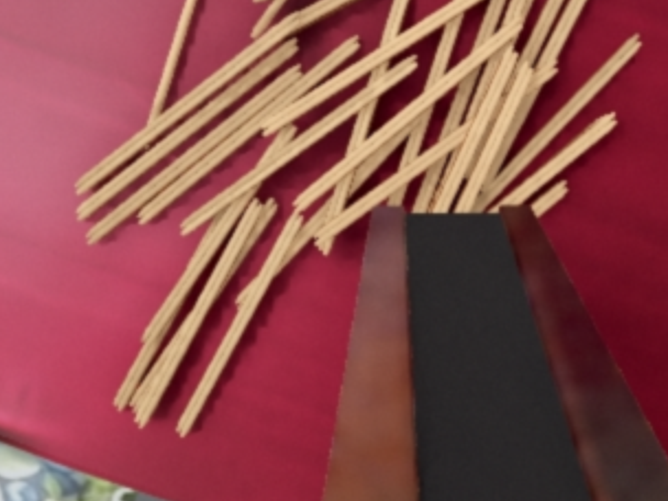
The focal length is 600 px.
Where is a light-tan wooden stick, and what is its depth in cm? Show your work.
Position in the image: (154, 390)
Edge pixels: (140, 421), (257, 206)
Span in the image = √((257 - 140)² + (421 - 206)²) = 245 px
Real span ≈ 5.2 cm
Distance = focal length × real span / span in the image = 600 × 5.2 / 245 = 12.7 cm
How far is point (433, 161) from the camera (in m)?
0.118
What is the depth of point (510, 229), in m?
0.079
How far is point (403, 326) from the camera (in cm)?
6.3
